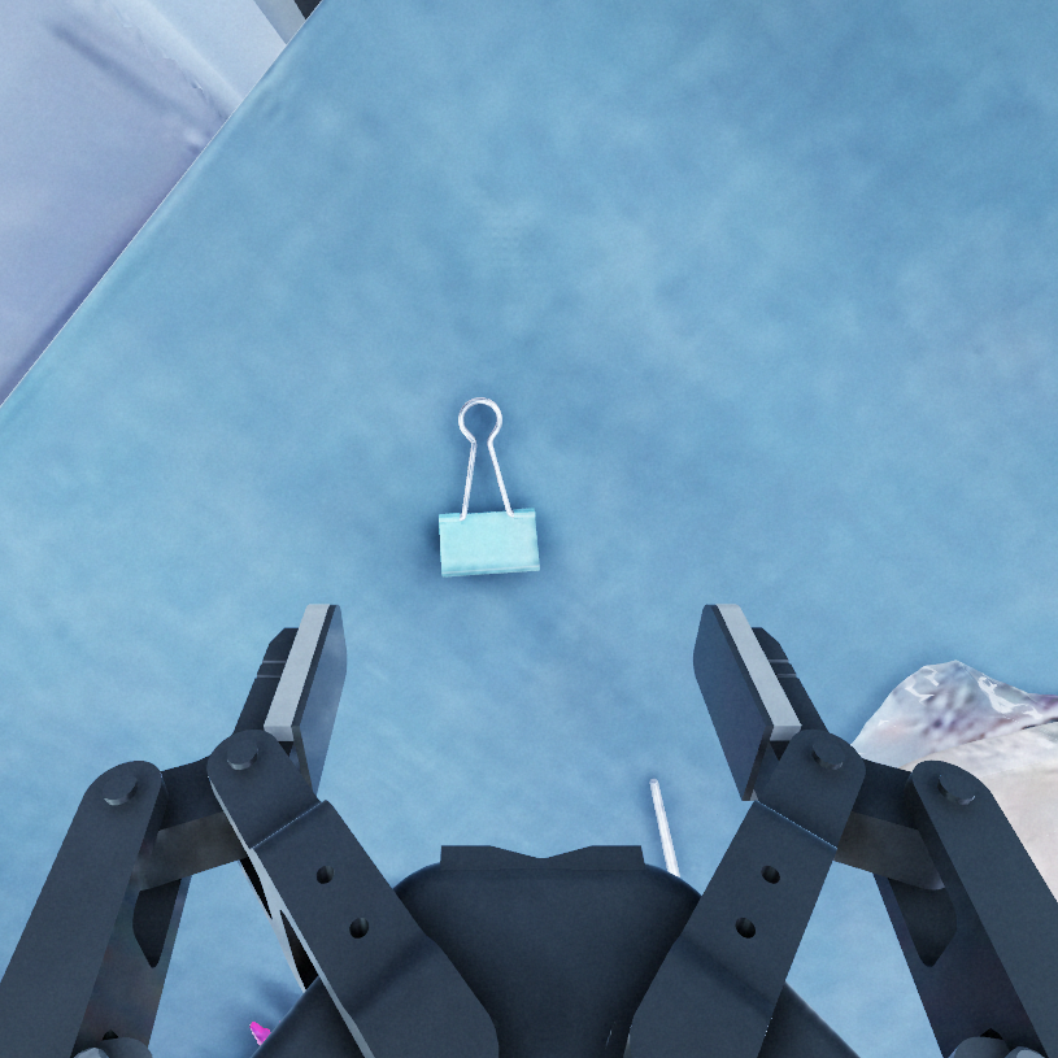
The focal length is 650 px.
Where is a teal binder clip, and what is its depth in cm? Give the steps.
Location: (496, 535)
Edges: (478, 397), (491, 573)
Span in the image = √((491 − 478)² + (573 − 397)²) = 176 px
Real span ≈ 5.4 cm
Distance from the camera = focal length × real span ÷ span in the image = 650 × 5.4 ÷ 176 = 19.9 cm
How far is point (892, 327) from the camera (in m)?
0.197
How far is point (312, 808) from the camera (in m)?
0.104
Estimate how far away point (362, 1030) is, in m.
0.073
